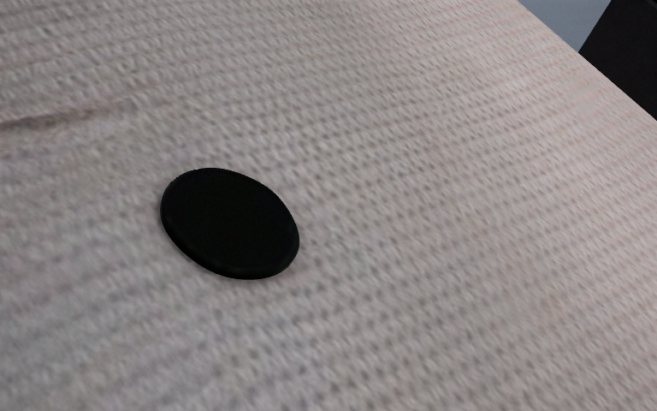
the point at (236, 241) distance to camera = 427 mm
the black round disc near (242, 212) distance to camera = 442 mm
the point at (233, 227) distance to camera = 433 mm
the point at (653, 102) distance to camera = 856 mm
the point at (198, 187) distance to camera = 443 mm
the point at (642, 50) distance to camera = 854 mm
the black round disc near (242, 212) to the point at (233, 227) dist = 11 mm
the point at (236, 241) distance from the point at (642, 50) = 536 mm
